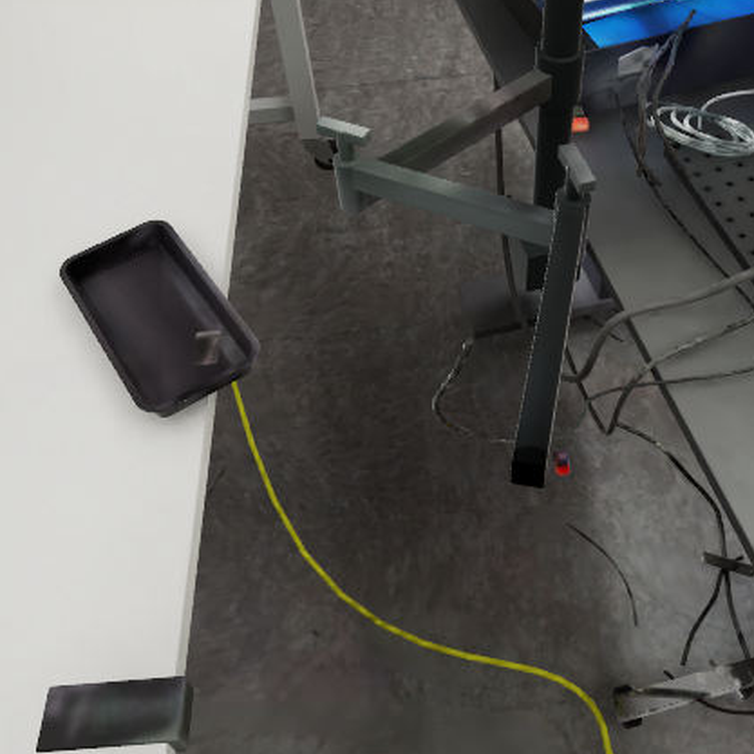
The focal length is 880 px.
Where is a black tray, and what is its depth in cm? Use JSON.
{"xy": [134, 270], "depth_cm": 91.0}
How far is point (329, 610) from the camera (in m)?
1.484
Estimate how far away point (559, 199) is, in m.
0.587
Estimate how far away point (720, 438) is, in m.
0.761
